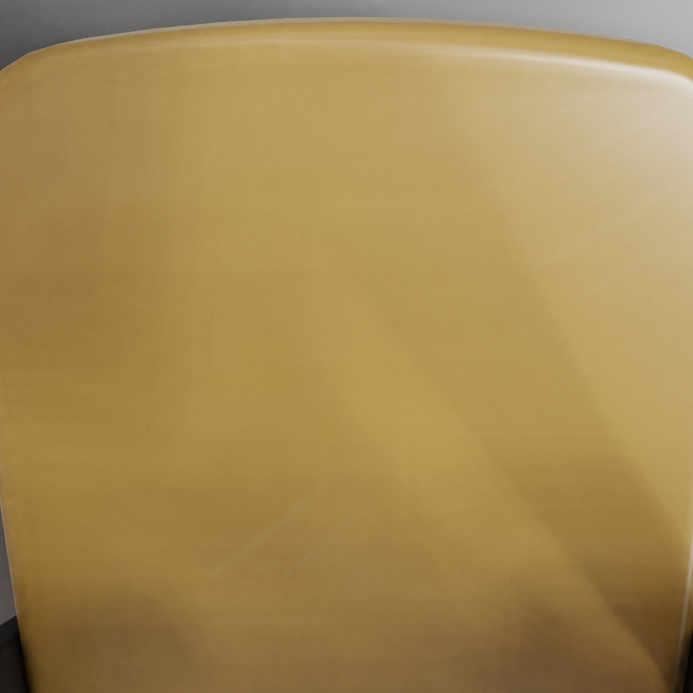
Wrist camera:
Operator: please estimate depth for the spot at pixel (114, 600)
Use a full sentence.
Robot: From the viewpoint of this photo, the spot at pixel (114, 600) is 9.4 cm away.
Operator: How far does the camera sit from the spot at pixel (44, 519)? Use a full sentence.
Robot: The photo places the spot at pixel (44, 519) at a depth of 9.0 cm.
Operator: Less than 19 cm from the camera: is that where the spot at pixel (335, 489) is? (yes/no)
Robot: yes
